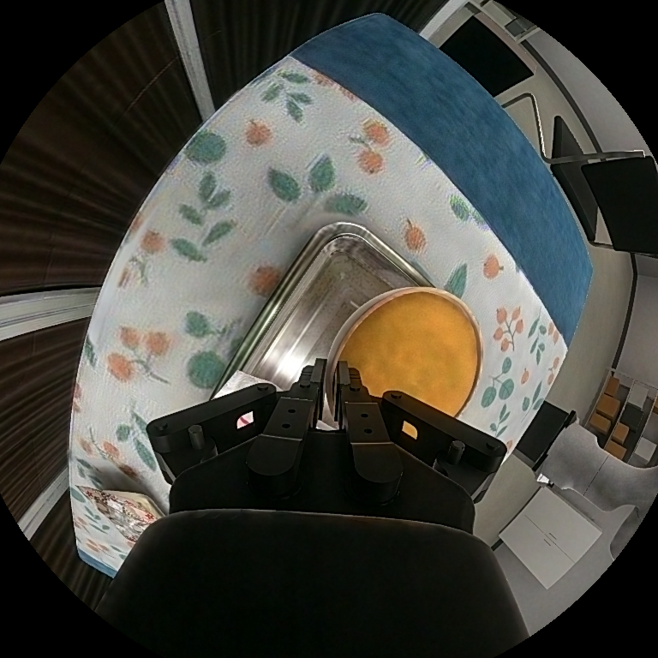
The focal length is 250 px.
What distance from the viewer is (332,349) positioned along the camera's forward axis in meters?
0.144

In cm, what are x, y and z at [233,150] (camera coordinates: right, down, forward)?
(-7.6, -14.2, 15.7)

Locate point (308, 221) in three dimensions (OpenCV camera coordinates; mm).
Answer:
(-16, -84, 185)

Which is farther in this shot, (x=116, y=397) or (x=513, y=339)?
(x=513, y=339)

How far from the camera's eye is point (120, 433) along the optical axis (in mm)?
182

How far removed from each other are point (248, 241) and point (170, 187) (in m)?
0.085

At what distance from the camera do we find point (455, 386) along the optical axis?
16.7 cm

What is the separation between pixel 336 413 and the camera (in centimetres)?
12.3

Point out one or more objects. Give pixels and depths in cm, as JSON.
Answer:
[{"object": "snack bag", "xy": [117, 512], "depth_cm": 16.3}]

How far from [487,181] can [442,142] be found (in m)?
0.070

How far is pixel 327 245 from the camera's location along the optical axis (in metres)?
0.178

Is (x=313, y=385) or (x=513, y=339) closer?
(x=313, y=385)

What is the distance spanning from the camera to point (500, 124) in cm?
19.9

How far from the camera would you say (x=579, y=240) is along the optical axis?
0.892ft

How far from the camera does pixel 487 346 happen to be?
251 mm

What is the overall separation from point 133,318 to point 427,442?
0.224 metres
